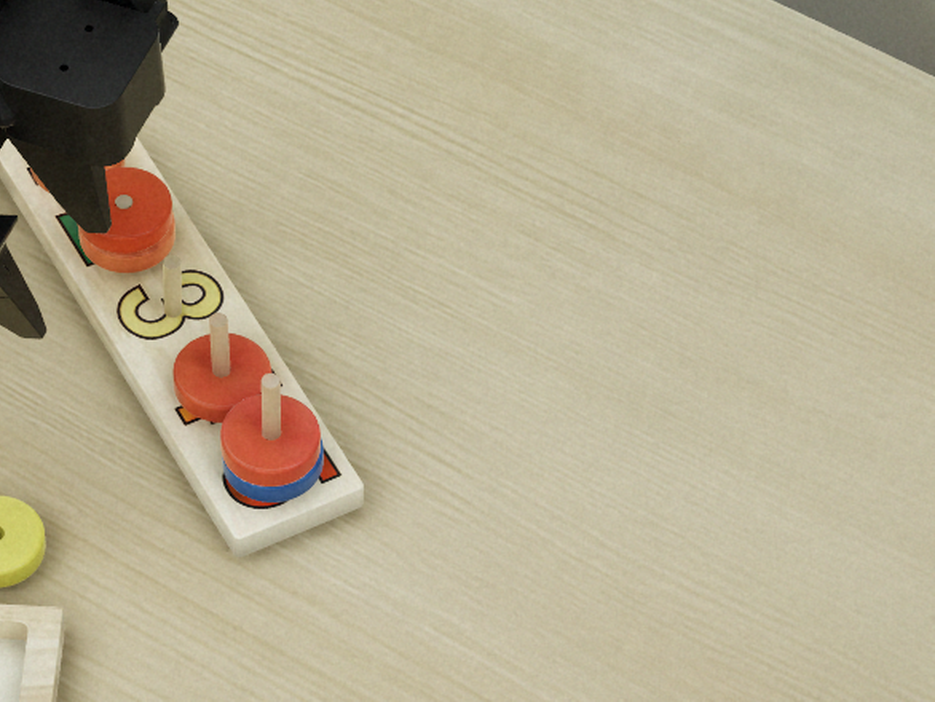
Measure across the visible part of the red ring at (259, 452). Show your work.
Real span ≈ 3.7 cm
Opposite edges: (220, 440), (320, 440)
Apparent span = 320 - 220 = 100 px
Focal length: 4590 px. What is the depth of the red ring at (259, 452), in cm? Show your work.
Distance from the camera = focal length × real span / apparent span = 4590 × 3.7 / 100 = 169.8 cm
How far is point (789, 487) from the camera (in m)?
1.71
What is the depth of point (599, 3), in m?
1.86
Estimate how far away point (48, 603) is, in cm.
167.3
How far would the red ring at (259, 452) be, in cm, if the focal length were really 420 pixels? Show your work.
Distance from the camera = focal length × real span / apparent span = 420 × 3.7 / 100 = 15.5 cm
